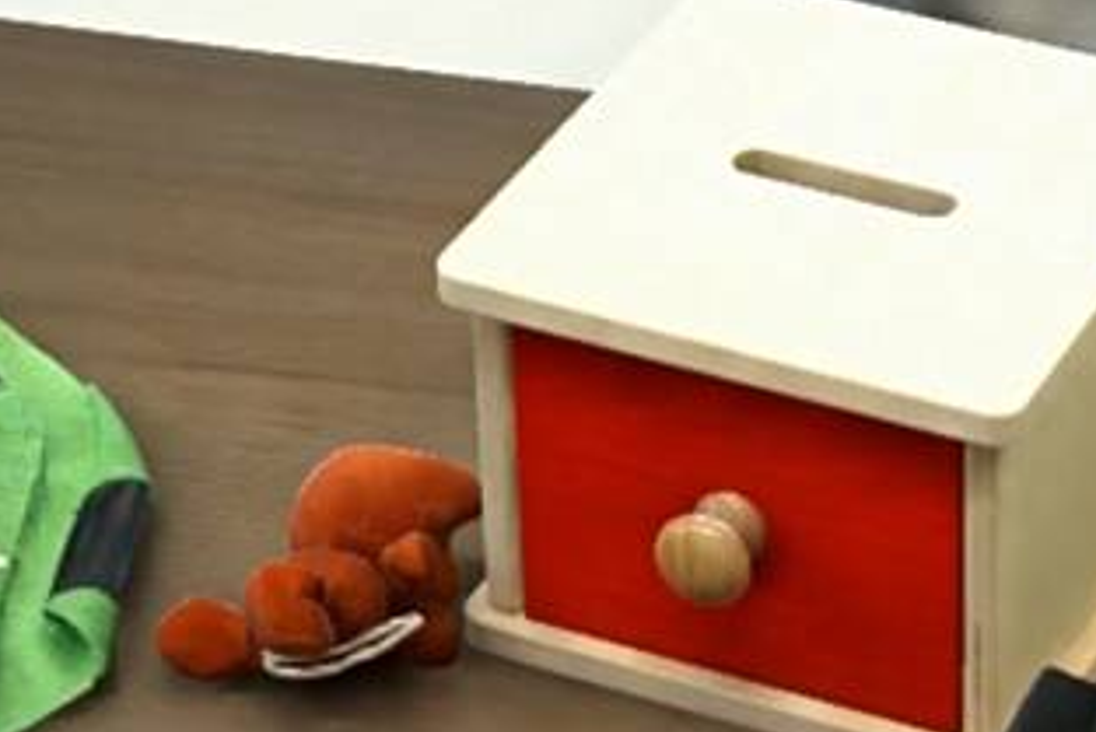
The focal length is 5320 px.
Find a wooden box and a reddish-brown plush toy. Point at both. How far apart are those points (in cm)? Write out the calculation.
Wooden box: pixel (761, 236), depth ≈ 124.2 cm
Reddish-brown plush toy: pixel (355, 537), depth ≈ 127.3 cm
Offset in the image plane ≈ 12.2 cm
Depth offset = 127.3 - 124.2 = 3.1 cm
Straight-line distance = sqrt(offset in the image plane^2 + depth offset^2) = sqrt(12.2^2 + 3.1^2) = 12.6 cm
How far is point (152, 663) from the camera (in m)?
1.282
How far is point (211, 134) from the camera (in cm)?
149.5
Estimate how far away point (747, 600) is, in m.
1.247
